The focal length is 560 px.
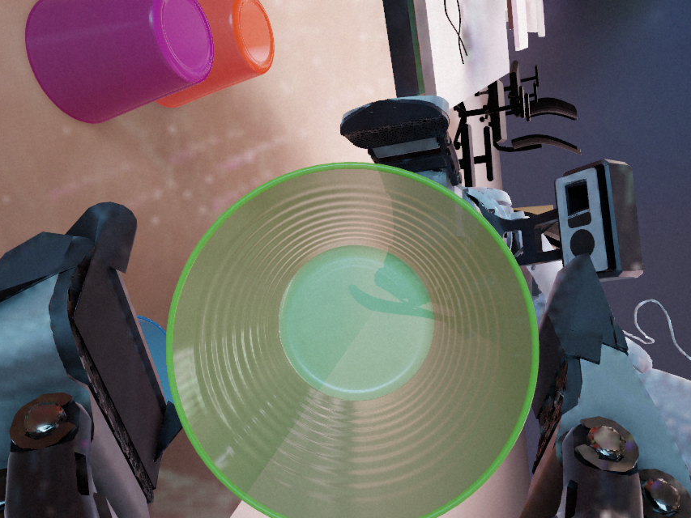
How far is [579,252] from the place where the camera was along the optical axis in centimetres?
33.3

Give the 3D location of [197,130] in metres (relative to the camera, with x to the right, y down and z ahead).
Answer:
(-0.121, -0.105, 0.458)

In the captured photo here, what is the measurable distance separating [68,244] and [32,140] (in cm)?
26.8

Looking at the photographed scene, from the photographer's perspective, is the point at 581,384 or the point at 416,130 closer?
the point at 581,384

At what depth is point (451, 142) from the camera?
0.33 m

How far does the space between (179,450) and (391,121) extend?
28.7 cm

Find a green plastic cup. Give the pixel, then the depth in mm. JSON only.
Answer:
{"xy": [378, 325], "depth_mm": 197}

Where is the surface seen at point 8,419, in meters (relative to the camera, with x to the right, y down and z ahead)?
(-0.050, 0.024, 0.083)

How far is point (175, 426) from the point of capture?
12.6 centimetres

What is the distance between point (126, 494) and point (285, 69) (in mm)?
571

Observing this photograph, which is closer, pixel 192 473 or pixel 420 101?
pixel 420 101

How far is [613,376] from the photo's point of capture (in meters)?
0.10

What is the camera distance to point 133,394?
111 mm

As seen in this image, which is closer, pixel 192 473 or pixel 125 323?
pixel 125 323

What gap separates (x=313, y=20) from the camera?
68.1 centimetres

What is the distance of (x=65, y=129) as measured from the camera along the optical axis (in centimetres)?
33.8

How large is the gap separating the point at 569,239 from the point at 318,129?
406 millimetres

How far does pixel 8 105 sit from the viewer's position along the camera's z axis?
0.30 meters
